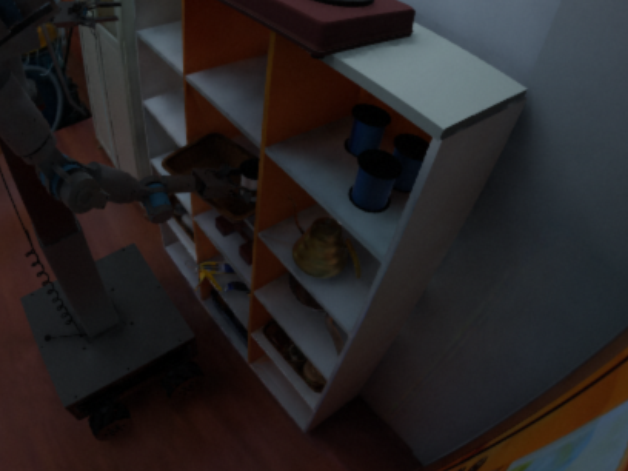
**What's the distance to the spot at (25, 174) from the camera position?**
Roughly 3.0 feet from the viewpoint.

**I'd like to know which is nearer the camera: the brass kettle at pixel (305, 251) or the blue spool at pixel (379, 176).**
Should be the blue spool.

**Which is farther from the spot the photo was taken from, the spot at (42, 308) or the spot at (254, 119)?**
The spot at (42, 308), it's more distant.

